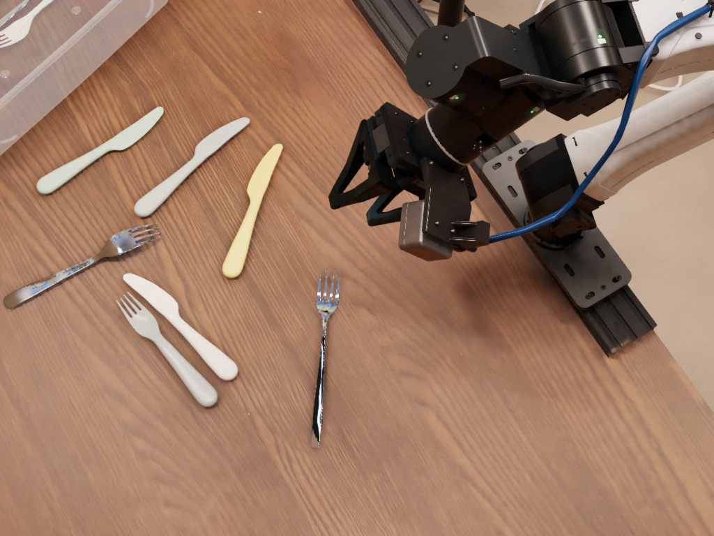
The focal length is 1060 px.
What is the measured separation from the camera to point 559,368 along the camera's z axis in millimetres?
1147

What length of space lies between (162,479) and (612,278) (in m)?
0.523

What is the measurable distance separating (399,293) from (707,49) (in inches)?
18.25

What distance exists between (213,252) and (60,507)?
31.8cm

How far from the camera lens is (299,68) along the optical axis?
4.199ft

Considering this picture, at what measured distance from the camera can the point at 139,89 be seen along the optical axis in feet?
4.170

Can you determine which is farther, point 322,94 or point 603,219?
point 603,219

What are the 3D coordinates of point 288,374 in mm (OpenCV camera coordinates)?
(-74, 115, 1147)

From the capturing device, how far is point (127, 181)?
1.229 m

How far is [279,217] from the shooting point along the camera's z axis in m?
1.212

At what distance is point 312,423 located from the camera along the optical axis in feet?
3.687

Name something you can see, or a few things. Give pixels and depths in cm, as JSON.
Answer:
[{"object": "light grey fork", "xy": [142, 318], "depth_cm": 116.8}, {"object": "silver fork", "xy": [325, 313], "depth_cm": 116.6}, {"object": "yellow knife", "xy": [256, 181], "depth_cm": 122.0}, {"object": "white knife", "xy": [169, 311], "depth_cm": 116.6}, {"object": "pale green knife", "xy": [53, 178], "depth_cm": 122.2}, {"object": "light grey knife", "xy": [208, 149], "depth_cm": 123.4}]

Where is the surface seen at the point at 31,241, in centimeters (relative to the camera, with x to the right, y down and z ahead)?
(-36.8, -3.0, 120.4)

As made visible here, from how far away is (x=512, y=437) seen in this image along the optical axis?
112.1 centimetres

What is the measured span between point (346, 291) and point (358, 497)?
0.742 ft

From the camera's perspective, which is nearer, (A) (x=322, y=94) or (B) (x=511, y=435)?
(B) (x=511, y=435)

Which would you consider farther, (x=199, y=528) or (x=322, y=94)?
(x=322, y=94)

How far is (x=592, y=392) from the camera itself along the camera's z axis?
44.79 inches
